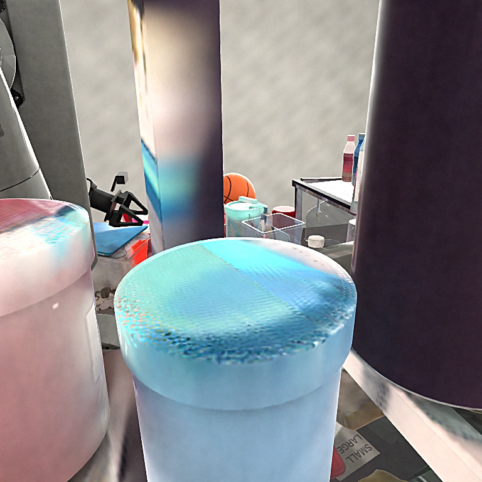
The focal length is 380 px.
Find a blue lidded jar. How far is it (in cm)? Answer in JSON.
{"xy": [265, 372], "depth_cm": 10.4}
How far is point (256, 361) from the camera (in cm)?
10.2
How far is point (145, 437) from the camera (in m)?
0.14
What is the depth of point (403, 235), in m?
0.15
